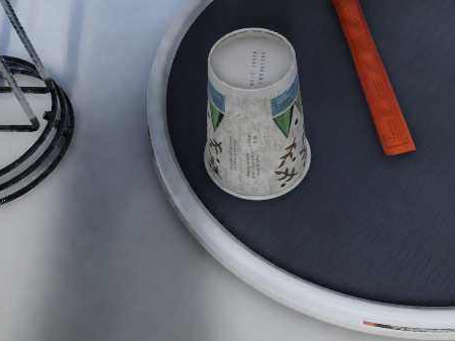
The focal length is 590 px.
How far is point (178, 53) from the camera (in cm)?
56.2
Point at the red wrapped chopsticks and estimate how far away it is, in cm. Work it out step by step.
Location: (392, 115)
Opposite edges: (360, 80), (385, 70)
Span in pixels = sqrt((385 - 360)**2 + (80 - 70)**2) = 27 px
True span ~ 2.5 cm
Distance = focal length * true span / span in pixels = 590 * 2.5 / 27 = 54.6 cm
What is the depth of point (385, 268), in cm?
42.9
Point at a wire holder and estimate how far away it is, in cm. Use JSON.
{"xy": [19, 92], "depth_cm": 45.5}
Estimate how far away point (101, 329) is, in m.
0.438
